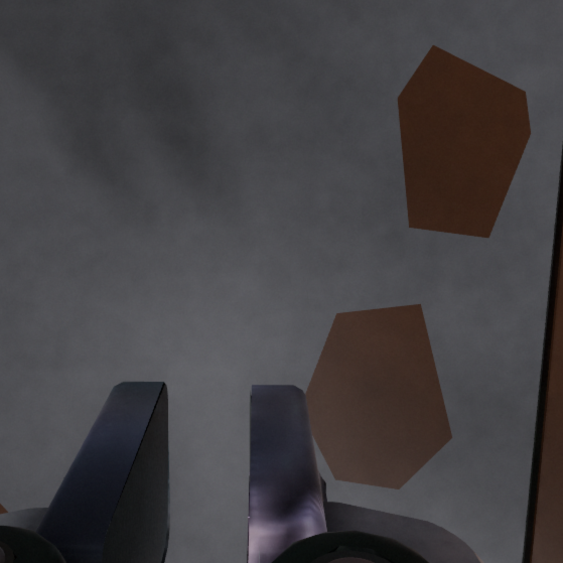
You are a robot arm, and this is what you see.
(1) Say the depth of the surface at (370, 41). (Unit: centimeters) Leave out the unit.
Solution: 13.2
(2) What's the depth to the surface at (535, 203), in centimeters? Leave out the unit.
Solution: 14.2
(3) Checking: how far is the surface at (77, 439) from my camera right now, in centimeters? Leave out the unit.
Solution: 14.6
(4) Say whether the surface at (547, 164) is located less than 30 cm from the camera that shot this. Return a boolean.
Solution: true
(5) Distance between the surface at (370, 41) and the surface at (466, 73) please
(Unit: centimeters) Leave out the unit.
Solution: 2.0
